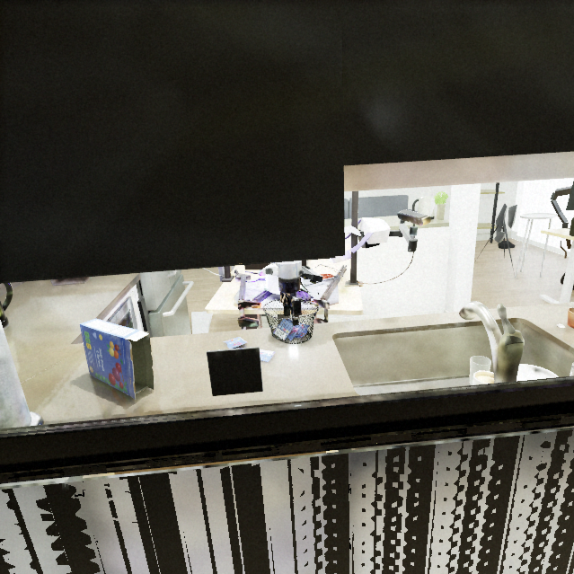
[request] For this image, is pixel 430,319 less than 300 cm away from the camera? Return a boolean.
[reply] True
[request] Pixel 430,319 to pixel 130,92, how far? Roughly is fine. Reply in plain English.
[reply] Pixel 130,92 lies at a distance from pixel 430,319 of about 123 cm.
[request] i need the depth for pixel 172,284
Roughly is fine. Reply in plain English.
[reply] The estimated depth of pixel 172,284 from the camera is 285 cm.
